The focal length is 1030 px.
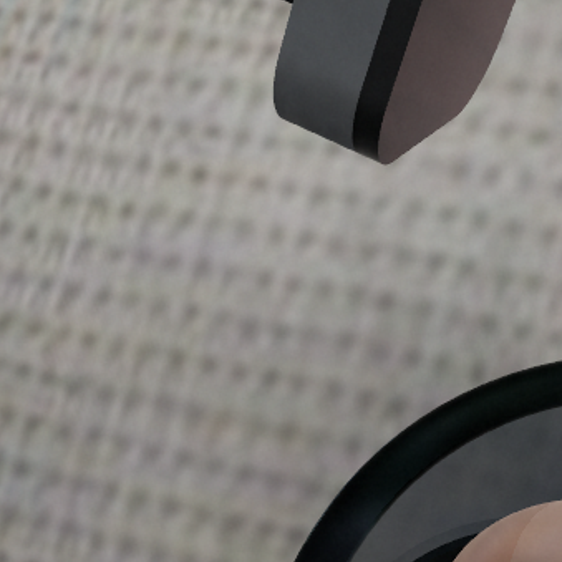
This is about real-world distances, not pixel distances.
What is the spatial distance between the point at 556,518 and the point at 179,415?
0.122 m

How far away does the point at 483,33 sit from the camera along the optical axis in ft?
0.217

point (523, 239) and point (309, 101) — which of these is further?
point (523, 239)

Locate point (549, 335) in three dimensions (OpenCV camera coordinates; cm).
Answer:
(6.3, 1.3, 23.8)

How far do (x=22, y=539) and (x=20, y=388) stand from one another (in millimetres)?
38

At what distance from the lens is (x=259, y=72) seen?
0.269 meters

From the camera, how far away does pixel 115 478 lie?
0.831ft

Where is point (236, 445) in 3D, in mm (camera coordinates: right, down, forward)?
(-11, 40, 249)

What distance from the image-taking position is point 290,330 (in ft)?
0.826

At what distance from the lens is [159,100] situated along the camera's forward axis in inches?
10.75

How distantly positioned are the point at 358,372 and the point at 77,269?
79 mm

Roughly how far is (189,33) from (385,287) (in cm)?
8.8

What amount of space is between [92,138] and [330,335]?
85 millimetres

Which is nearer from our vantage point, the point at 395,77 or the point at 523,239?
the point at 395,77

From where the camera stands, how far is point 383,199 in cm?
25.4

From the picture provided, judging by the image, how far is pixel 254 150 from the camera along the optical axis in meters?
0.264

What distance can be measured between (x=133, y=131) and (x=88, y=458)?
0.086 metres

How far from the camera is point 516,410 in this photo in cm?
11.2

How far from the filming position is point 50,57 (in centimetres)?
28.3

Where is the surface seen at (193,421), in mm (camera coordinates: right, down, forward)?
(-22, 35, 252)
